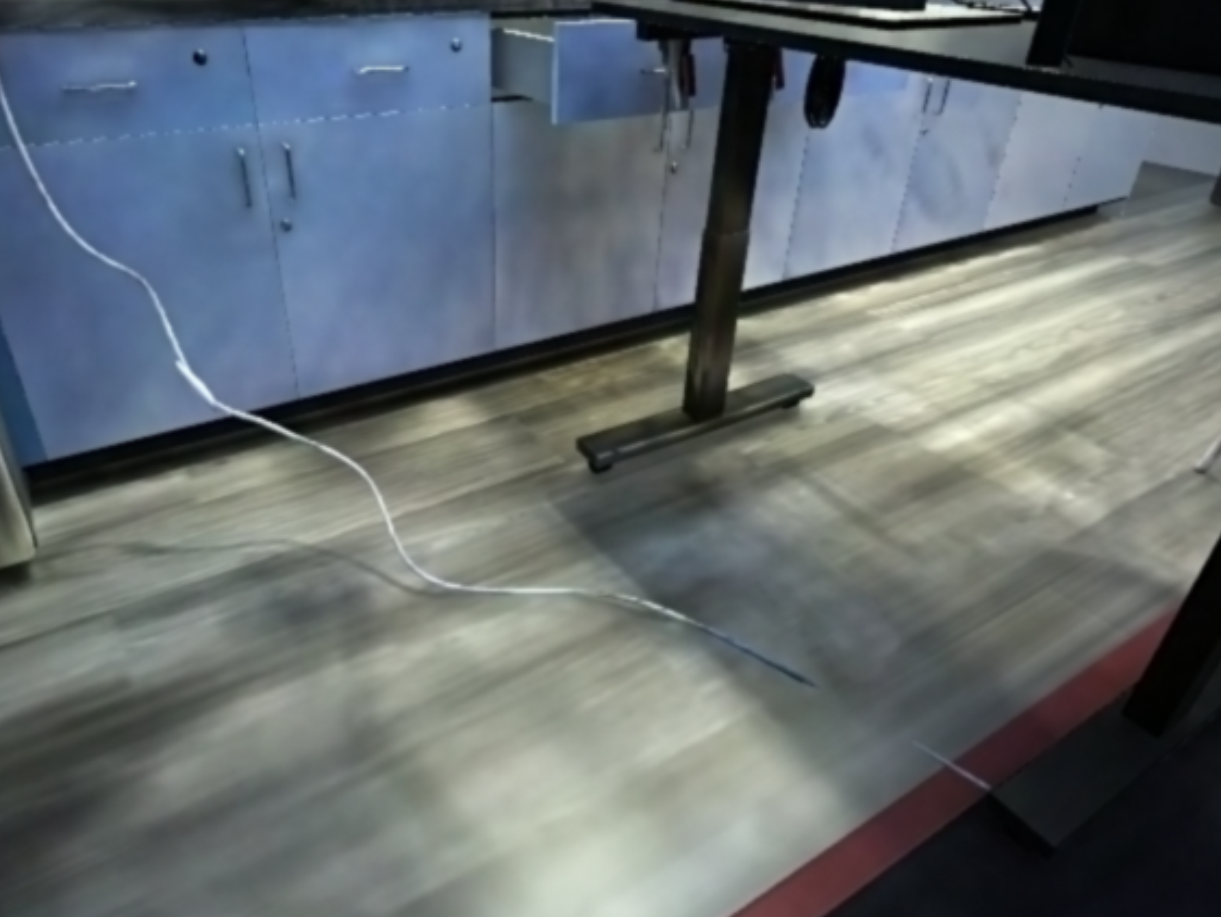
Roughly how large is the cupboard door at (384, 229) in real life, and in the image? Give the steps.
Real size: about 55.8 cm
Edges: (373, 115), (399, 373)
Apparent size = sqrt((399 - 373)^2 + (373 - 115)^2) = 259 px
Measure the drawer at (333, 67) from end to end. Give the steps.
Real size: about 48.1 cm
Edges: (247, 72), (490, 59)
Apparent size = sqrt((490 - 247)^2 + (72 - 59)^2) = 243 px
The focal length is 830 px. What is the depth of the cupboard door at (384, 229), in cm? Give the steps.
Depth = focal length * real size / apparent size = 830 * 55.8 / 259 = 178.8 cm
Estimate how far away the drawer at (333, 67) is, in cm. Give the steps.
Depth = focal length * real size / apparent size = 830 * 48.1 / 243 = 164.3 cm
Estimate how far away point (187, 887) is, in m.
0.977
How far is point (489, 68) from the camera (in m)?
1.695
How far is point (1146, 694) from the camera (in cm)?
111.0
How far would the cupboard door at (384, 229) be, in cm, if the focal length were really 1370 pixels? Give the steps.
Depth = focal length * real size / apparent size = 1370 * 55.8 / 259 = 295.2 cm
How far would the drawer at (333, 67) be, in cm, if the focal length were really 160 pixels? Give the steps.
Depth = focal length * real size / apparent size = 160 * 48.1 / 243 = 31.7 cm
